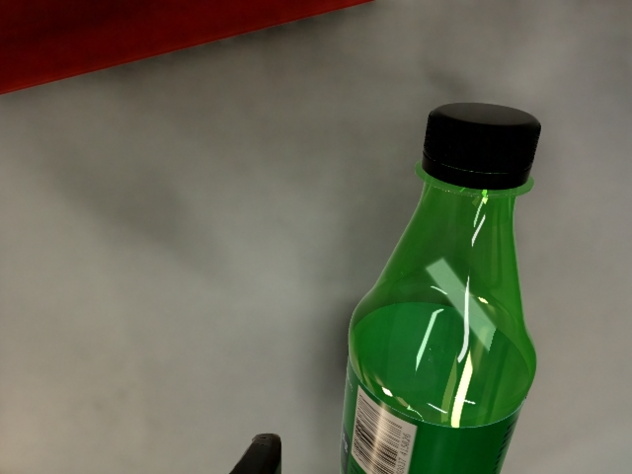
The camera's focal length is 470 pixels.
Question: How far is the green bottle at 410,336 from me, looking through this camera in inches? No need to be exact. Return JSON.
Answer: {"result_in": 5}

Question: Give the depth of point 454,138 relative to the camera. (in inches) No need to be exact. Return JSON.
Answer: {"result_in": 5}

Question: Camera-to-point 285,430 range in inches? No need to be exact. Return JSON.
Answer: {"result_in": 9}

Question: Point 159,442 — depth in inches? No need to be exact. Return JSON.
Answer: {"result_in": 10}

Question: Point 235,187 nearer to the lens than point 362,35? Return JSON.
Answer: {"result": false}

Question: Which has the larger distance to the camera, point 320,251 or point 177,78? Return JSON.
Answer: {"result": "point 320,251"}

